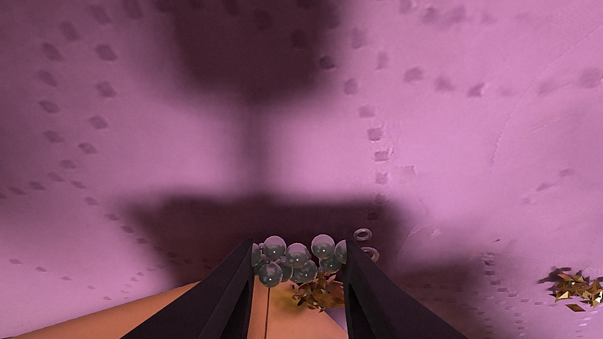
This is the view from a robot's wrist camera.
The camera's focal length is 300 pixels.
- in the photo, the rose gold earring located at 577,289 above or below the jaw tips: below
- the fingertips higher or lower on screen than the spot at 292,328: higher
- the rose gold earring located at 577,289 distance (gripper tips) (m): 0.12
